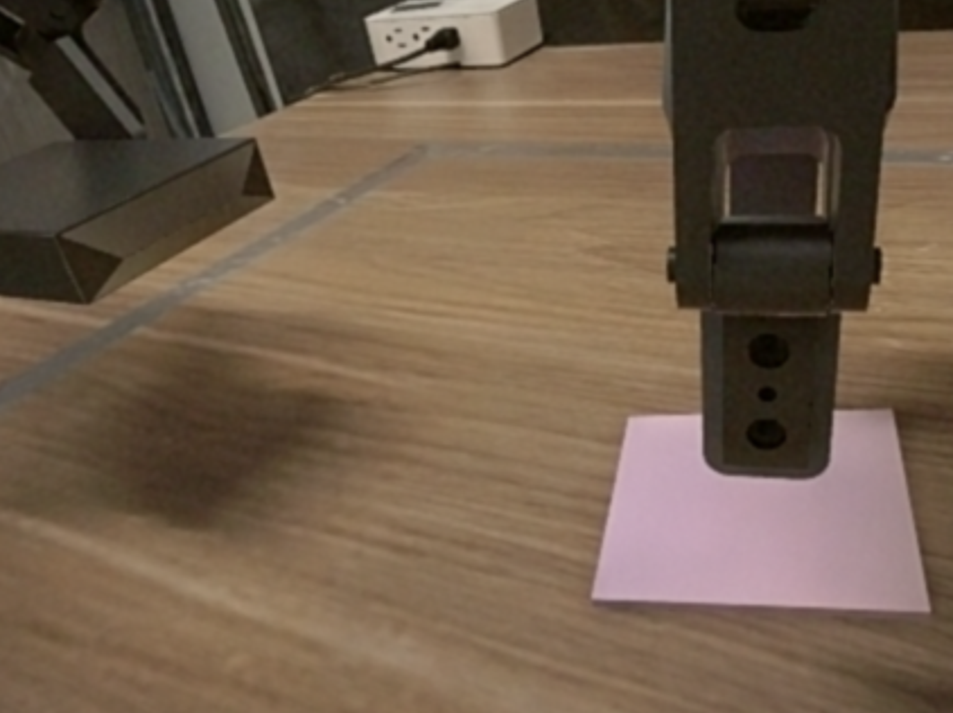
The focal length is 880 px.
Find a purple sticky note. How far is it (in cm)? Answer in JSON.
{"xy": [798, 567], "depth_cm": 21.2}
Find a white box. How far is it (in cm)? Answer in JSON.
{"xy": [461, 21], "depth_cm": 74.2}
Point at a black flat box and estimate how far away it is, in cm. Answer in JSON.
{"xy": [134, 192], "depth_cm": 21.7}
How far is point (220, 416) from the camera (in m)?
0.320
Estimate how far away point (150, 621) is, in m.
0.234
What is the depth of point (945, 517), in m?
0.224
